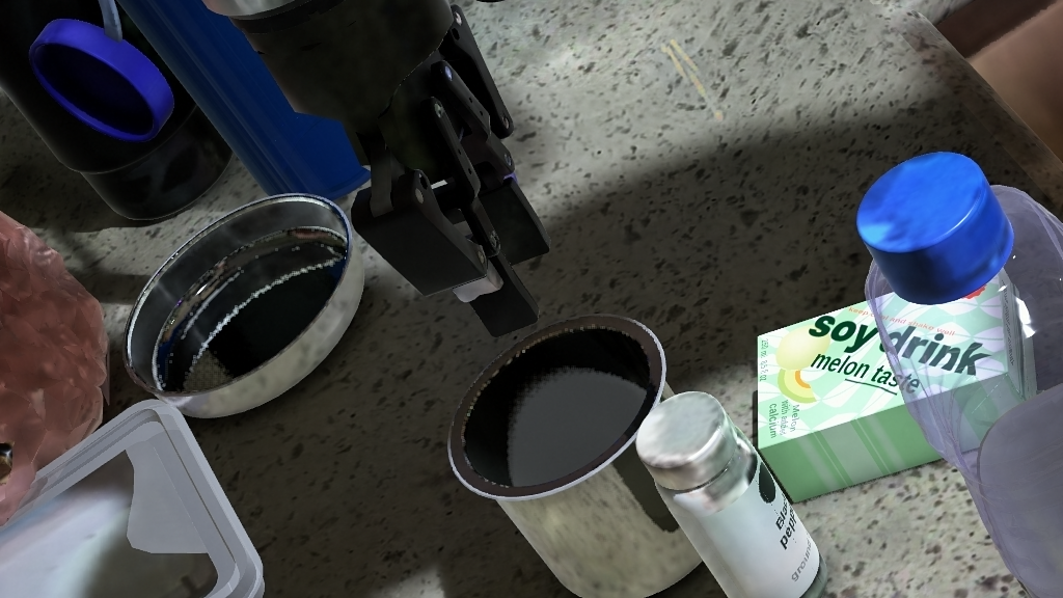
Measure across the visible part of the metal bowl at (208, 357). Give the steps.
Actual size: about 13.1 cm
Edges: (144, 389), (349, 225)
Size in pixels = sqrt((349 - 144)^2 + (389 - 225)^2) = 263 px
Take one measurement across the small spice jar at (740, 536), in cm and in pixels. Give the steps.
Actual size: about 4.1 cm
Edges: (703, 561), (789, 504)
Size in pixels = sqrt((789 - 703)^2 + (561 - 504)^2) = 103 px
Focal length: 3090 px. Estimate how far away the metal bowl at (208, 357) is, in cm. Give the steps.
Depth = focal length * actual size / size in pixels = 3090 * 13.1 / 263 = 153.9 cm
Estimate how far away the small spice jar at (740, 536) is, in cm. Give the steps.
Depth = focal length * actual size / size in pixels = 3090 * 4.1 / 103 = 123.0 cm
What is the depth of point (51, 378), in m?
1.527
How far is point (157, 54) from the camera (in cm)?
160.5
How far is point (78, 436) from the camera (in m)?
1.538
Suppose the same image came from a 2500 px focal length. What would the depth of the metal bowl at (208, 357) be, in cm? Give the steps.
Depth = focal length * actual size / size in pixels = 2500 * 13.1 / 263 = 124.5 cm
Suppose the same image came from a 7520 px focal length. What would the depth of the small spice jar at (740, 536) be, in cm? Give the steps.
Depth = focal length * actual size / size in pixels = 7520 * 4.1 / 103 = 299.3 cm
